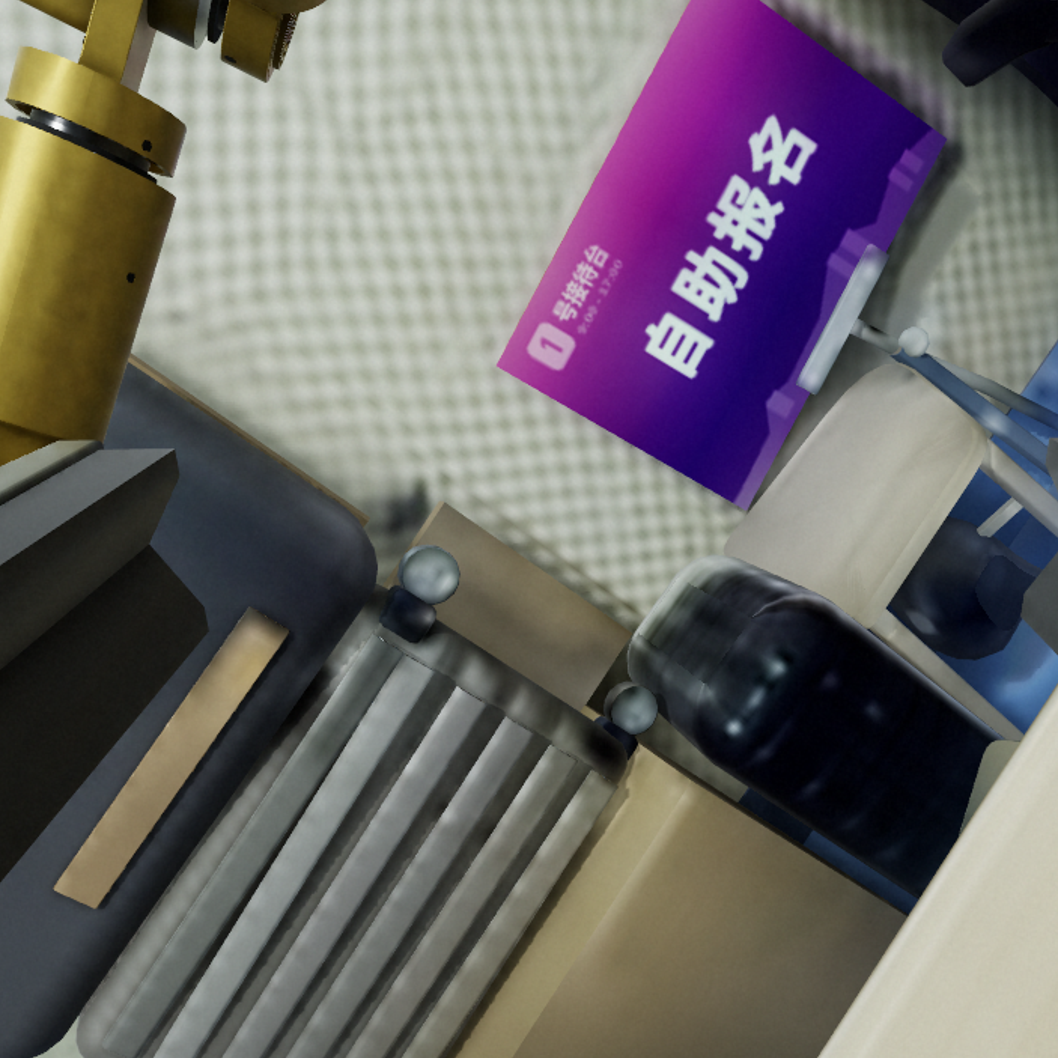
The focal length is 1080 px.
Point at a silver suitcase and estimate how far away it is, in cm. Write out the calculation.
Location: (303, 890)
Opposite edges: (237, 786), (502, 967)
Size in the image = √((502 - 237)² + (967 - 786)²) = 321 px
Actual size ≈ 35.0 cm
Distance from the camera = focal length · actual size / size in the image = 1080 · 35.0 / 321 = 117.8 cm
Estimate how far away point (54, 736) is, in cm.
8.6
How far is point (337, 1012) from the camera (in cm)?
115.1
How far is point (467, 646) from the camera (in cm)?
116.6
